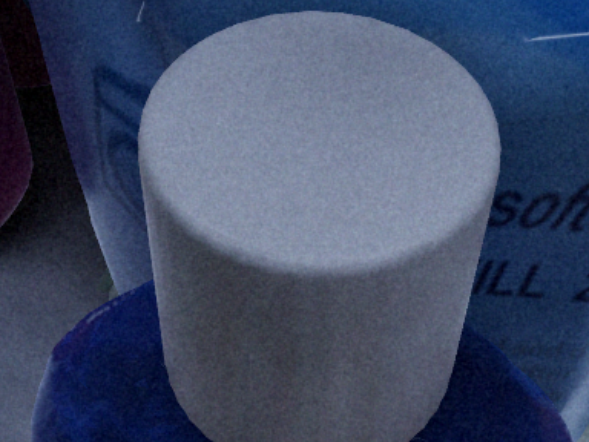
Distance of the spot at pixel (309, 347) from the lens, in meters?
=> Approx. 0.079 meters.
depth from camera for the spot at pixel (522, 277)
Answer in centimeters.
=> Approx. 14.5 centimeters.
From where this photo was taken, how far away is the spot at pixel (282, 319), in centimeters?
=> Approx. 7.7 centimeters.
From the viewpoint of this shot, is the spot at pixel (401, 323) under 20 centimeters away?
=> Yes.
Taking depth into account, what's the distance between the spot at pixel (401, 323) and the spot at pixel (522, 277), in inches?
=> Approx. 2.8 inches.
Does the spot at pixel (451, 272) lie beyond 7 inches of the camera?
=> No.
